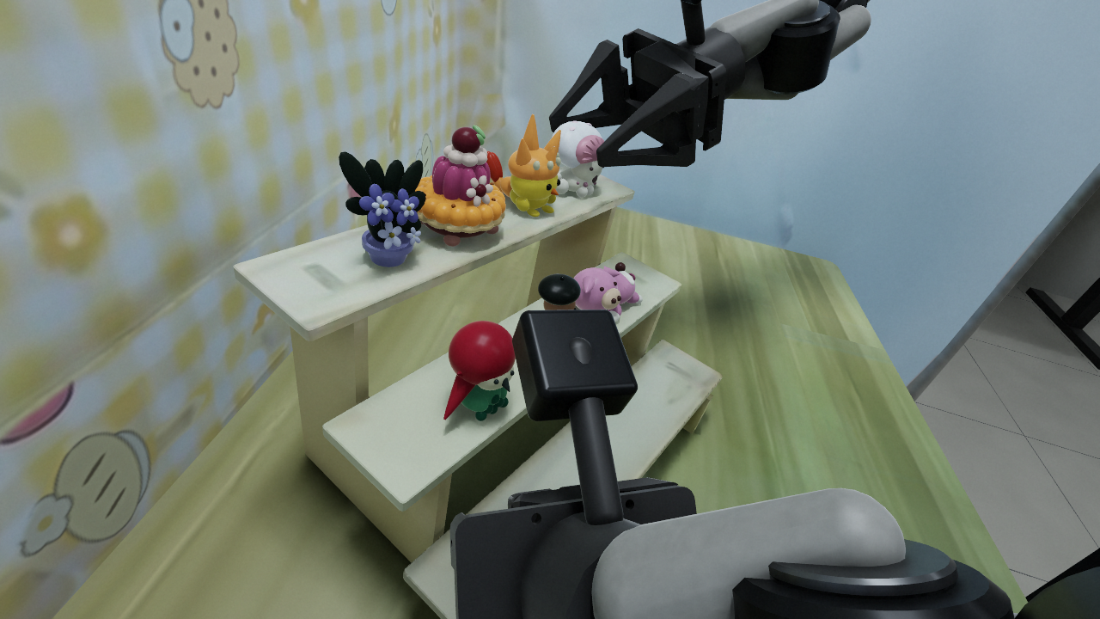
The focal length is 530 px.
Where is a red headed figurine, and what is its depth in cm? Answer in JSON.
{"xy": [479, 340], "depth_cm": 26.4}
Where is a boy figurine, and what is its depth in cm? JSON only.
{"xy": [564, 297], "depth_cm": 31.0}
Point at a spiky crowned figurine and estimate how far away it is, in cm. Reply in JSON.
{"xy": [538, 167], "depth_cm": 34.4}
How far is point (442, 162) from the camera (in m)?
0.299
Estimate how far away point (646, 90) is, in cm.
45.2
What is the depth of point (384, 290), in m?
0.268
